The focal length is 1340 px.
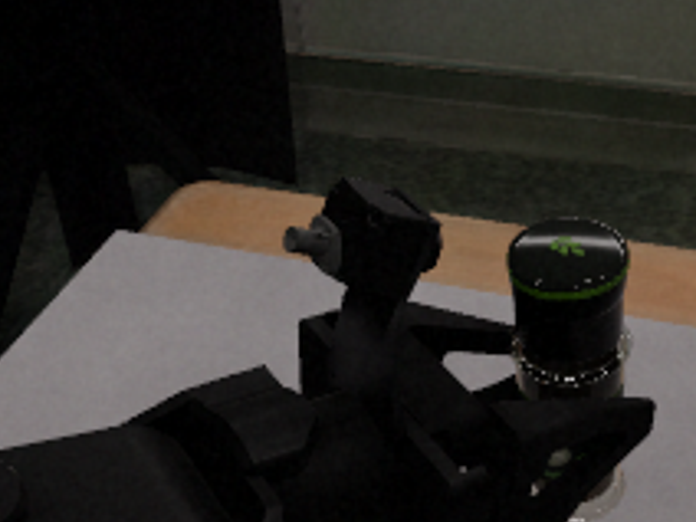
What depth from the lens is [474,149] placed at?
6.763ft

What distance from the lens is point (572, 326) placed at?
1.414ft

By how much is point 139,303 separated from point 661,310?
306 millimetres

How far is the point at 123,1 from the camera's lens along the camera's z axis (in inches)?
67.96

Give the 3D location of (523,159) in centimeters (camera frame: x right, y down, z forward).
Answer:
(26.5, -15.2, 202.8)

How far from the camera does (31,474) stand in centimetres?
39.2

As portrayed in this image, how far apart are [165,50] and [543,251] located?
4.494ft

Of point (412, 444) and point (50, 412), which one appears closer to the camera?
point (412, 444)

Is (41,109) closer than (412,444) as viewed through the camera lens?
No

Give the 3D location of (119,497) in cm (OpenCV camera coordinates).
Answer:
(-6.6, 6.9, 38.8)

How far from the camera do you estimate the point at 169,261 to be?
829mm

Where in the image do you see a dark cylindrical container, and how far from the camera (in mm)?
(582, 257), 429 mm

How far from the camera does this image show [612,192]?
1.93 metres

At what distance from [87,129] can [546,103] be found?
781 millimetres

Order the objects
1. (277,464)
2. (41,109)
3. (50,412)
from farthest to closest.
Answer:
(41,109), (50,412), (277,464)

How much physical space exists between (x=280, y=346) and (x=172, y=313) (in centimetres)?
7.5

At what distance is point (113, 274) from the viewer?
82.3cm

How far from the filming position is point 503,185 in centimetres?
197.3
